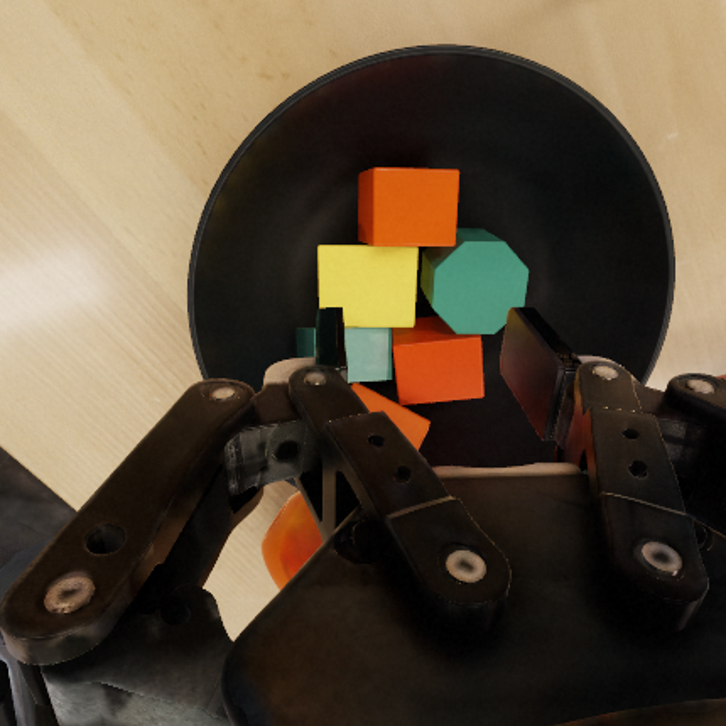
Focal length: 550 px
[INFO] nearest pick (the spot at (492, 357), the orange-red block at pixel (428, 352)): orange-red block at pixel (428, 352)
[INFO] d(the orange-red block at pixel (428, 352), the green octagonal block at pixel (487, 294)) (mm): 33
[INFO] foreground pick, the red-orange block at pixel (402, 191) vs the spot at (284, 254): red-orange block at pixel (402, 191)
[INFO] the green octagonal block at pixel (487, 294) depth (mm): 215
